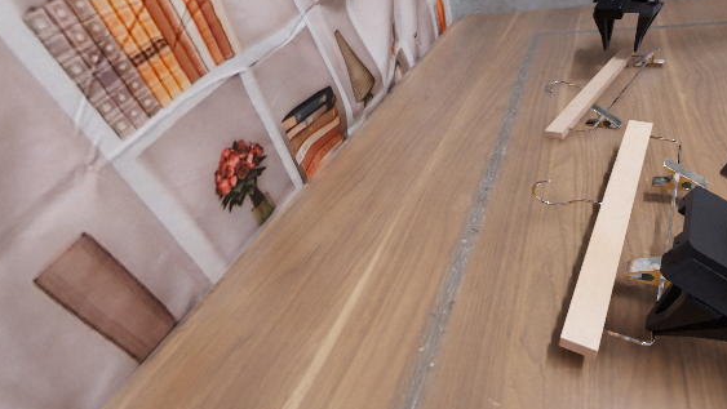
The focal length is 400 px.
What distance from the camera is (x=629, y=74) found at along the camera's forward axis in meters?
0.696

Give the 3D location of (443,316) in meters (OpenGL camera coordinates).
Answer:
(0.079, -0.110, -0.378)

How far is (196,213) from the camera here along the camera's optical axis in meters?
0.465

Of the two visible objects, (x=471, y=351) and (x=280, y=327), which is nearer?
(x=471, y=351)

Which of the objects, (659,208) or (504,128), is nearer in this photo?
(659,208)

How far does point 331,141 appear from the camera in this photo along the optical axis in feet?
2.313

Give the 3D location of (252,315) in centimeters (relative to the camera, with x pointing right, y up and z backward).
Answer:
(-11.7, -12.1, -44.0)

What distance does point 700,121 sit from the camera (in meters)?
0.532

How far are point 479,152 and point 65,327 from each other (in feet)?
1.706

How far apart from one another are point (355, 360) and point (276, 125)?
0.347 m

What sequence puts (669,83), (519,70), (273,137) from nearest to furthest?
(273,137) < (669,83) < (519,70)

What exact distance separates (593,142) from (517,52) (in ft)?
1.419

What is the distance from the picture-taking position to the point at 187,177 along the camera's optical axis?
0.453 metres

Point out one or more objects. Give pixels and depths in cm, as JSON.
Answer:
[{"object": "wooden hanger", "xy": [621, 59], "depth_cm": 71.6}]

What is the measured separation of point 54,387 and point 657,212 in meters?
0.603

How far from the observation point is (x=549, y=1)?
3.631ft

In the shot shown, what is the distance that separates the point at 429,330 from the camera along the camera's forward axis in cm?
36.9

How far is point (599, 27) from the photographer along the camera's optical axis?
0.694m
